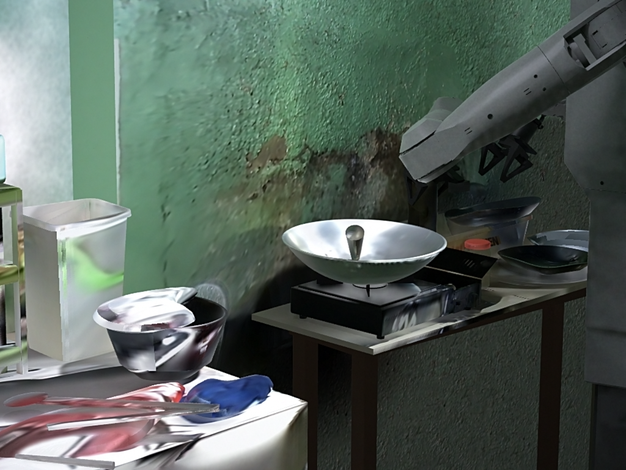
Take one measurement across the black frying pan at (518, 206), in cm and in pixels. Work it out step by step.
Actual span ≈ 21.2 cm
Edge pixels: (448, 220), (537, 205)
Apparent span = √((537 − 448)² + (220 − 205)²) = 90 px
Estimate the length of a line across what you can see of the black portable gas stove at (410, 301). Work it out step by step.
Actual span ≈ 38.2 cm
Edge pixels: (298, 316), (480, 293)
Apparent span = √((480 − 298)² + (316 − 293)²) = 183 px
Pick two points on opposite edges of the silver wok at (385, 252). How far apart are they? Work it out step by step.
Actual span ≈ 29.3 cm
Edge pixels: (292, 252), (439, 252)
Apparent span = 439 − 292 = 147 px
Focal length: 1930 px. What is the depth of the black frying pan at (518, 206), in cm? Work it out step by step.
Depth = focal length × actual span ÷ apparent span = 1930 × 21.2 ÷ 90 = 454.6 cm
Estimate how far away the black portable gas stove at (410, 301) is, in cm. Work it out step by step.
Depth = focal length × actual span ÷ apparent span = 1930 × 38.2 ÷ 183 = 402.9 cm
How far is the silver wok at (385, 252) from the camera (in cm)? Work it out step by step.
Depth = focal length × actual span ÷ apparent span = 1930 × 29.3 ÷ 147 = 384.7 cm
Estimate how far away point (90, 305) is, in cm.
367.0
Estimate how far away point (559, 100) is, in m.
3.703
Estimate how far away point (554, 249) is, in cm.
440.4
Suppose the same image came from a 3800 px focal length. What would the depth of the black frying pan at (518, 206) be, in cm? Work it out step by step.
Depth = focal length × actual span ÷ apparent span = 3800 × 21.2 ÷ 90 = 895.1 cm
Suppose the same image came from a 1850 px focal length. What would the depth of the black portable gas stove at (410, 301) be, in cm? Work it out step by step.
Depth = focal length × actual span ÷ apparent span = 1850 × 38.2 ÷ 183 = 386.2 cm
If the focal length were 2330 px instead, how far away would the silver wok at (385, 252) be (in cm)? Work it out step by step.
Depth = focal length × actual span ÷ apparent span = 2330 × 29.3 ÷ 147 = 464.4 cm
